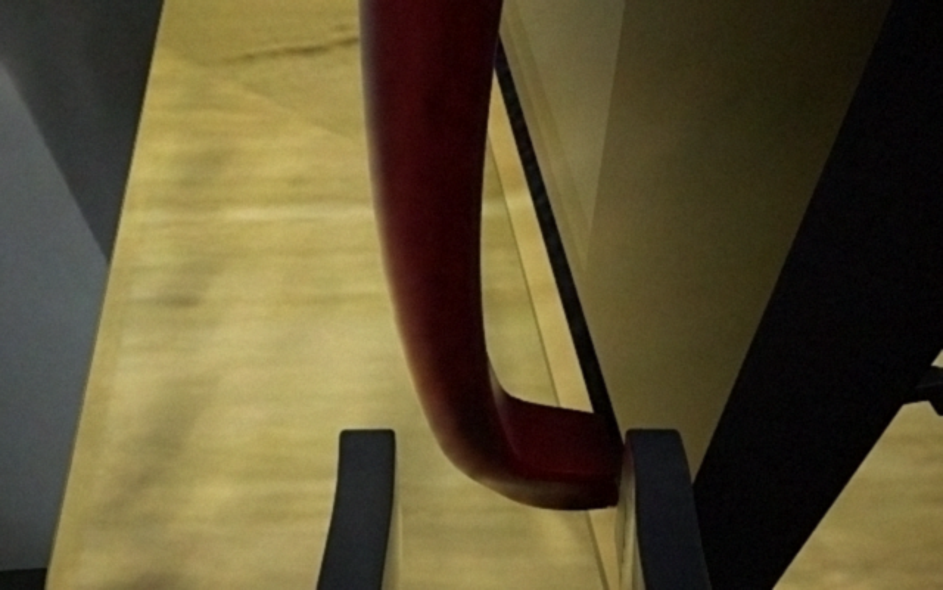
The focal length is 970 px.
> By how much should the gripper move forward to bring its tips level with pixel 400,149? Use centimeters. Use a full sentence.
Along where the gripper points, the separation between its tips and pixel 400,149 is 0.6 cm.
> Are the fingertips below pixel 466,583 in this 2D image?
No.
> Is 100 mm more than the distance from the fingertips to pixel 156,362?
No.
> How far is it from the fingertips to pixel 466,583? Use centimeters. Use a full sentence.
The gap from the gripper tips to pixel 466,583 is around 16.0 cm.
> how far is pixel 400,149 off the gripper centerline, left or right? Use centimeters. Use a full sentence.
I need to move sideways to line up with pixel 400,149, and the move is 1.4 cm left.
